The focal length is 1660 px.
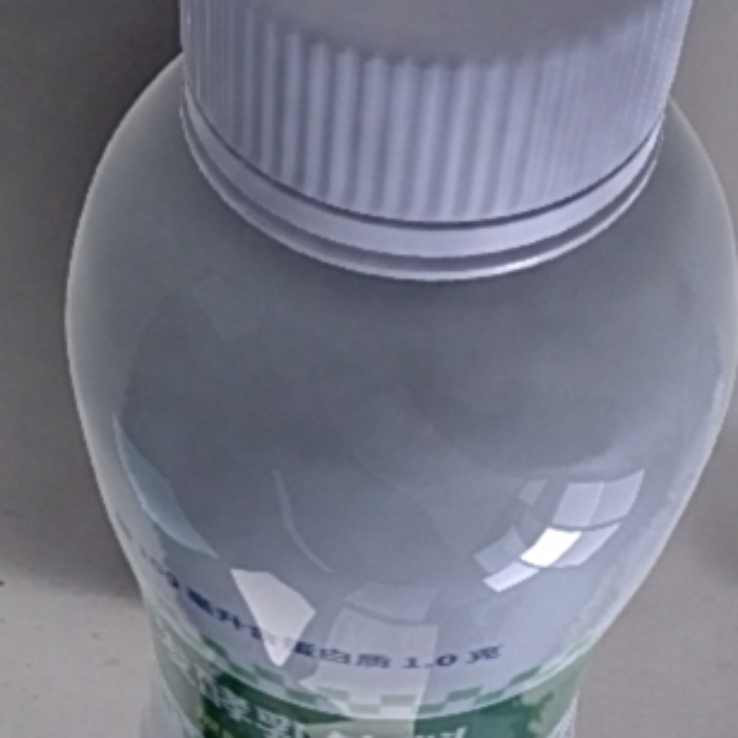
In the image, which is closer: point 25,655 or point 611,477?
point 611,477

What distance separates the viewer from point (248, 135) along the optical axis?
123 mm

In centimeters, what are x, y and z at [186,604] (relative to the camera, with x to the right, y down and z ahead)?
(-1.8, 2.3, 15.8)

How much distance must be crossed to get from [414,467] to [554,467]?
0.012 metres

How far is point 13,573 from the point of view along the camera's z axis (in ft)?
0.825

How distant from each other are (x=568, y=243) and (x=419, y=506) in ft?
0.079

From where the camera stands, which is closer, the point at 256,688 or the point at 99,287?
the point at 99,287

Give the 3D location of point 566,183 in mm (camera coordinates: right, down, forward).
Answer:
(14, -14, 123)

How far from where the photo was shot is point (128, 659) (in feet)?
0.914

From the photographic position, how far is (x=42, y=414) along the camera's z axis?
22.0 centimetres

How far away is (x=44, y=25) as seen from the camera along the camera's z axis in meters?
0.168

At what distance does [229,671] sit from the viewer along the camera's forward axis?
167 millimetres

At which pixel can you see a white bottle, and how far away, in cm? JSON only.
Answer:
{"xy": [361, 729], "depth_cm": 16.9}

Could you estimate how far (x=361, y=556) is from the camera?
13.8cm

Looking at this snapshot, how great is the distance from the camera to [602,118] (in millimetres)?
120

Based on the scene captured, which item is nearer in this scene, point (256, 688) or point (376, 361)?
point (376, 361)

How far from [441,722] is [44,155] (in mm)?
75
